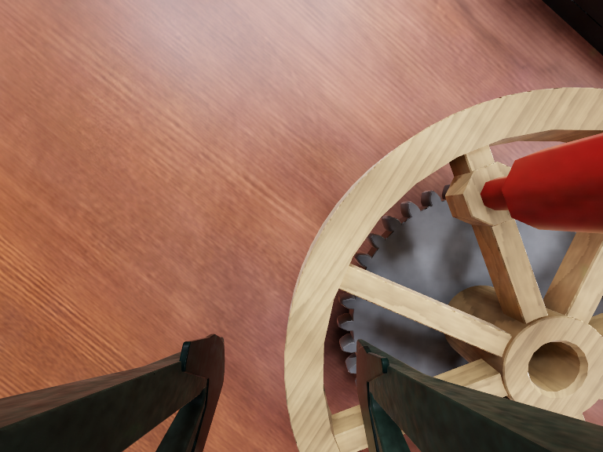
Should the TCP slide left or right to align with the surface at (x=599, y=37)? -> Right
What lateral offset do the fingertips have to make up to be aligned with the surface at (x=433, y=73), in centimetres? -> 6.3 centimetres to the right
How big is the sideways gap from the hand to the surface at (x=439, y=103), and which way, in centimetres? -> 6.6 centimetres to the right
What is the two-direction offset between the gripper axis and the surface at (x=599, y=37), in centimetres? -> 13.3 centimetres to the right and 12.2 centimetres up
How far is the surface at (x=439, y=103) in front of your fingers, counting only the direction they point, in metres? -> 0.034 metres
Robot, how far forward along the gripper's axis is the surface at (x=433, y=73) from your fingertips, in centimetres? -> 3.4 centimetres
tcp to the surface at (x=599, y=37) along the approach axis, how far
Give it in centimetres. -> 3.0 centimetres
